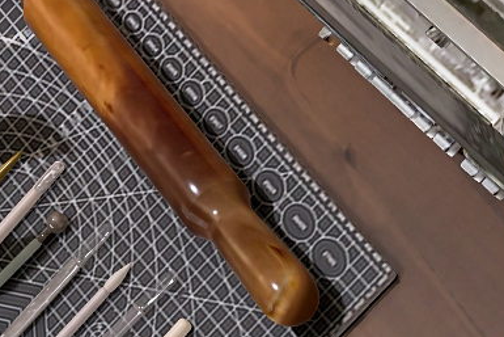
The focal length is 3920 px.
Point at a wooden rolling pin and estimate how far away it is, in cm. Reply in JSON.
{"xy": [245, 237], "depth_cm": 222.5}
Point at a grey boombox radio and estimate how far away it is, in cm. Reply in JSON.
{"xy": [473, 16], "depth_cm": 205.4}
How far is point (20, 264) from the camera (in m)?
2.36
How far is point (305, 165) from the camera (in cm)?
227.3
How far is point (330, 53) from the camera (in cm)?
229.8
